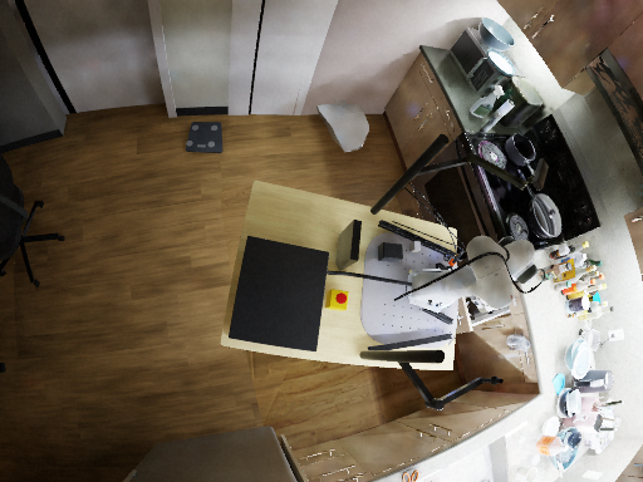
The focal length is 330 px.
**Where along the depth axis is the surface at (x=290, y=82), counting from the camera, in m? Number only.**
2.17

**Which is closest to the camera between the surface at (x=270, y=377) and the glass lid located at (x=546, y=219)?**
glass lid located at (x=546, y=219)

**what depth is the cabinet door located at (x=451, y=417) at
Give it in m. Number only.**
1.65

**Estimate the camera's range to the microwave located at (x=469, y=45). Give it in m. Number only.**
1.85

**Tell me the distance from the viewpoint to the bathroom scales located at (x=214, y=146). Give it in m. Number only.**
2.27

